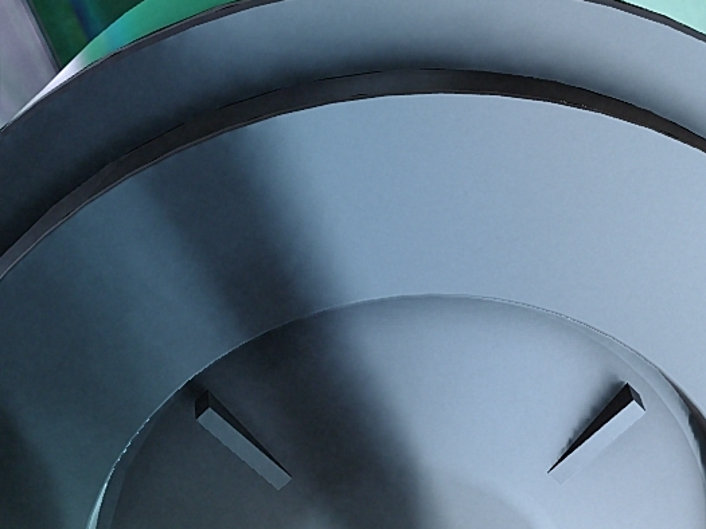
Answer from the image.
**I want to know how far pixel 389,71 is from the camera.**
111 mm

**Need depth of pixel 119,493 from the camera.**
125 mm

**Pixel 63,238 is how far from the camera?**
107 mm

